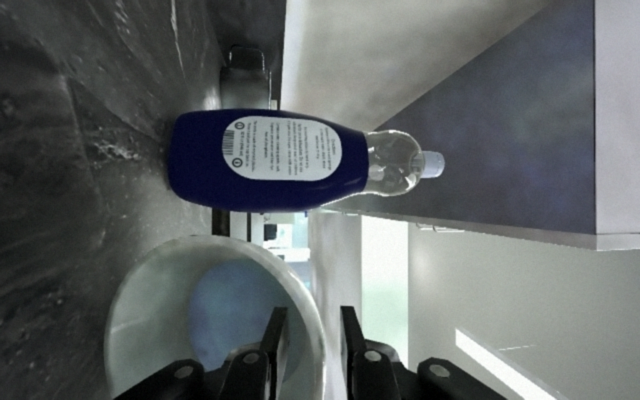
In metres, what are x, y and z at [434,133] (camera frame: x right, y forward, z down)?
(0.270, 0.575, -0.157)

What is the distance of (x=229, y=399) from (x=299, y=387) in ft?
0.286

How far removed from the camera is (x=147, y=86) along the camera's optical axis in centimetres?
17.3

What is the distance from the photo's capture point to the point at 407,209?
27.22 inches

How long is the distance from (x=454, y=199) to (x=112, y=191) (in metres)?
0.546

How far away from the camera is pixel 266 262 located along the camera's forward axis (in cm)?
10.8

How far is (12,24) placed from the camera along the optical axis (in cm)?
8.4

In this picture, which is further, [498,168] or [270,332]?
[498,168]

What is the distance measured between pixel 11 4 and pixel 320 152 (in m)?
0.179

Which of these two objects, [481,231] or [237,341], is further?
[481,231]

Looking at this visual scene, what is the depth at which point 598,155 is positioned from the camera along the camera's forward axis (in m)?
0.286

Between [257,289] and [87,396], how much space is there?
90mm

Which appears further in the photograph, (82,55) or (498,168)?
(498,168)

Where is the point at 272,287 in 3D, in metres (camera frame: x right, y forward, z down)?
(-0.029, 0.148, 0.053)

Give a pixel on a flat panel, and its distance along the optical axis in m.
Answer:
[536, 235], 0.351 m

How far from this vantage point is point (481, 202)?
444 millimetres

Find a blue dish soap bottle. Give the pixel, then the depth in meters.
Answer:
(213, 175), 0.202 meters

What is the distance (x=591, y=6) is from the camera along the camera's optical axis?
0.951 ft

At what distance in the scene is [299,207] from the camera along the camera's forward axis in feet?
0.735
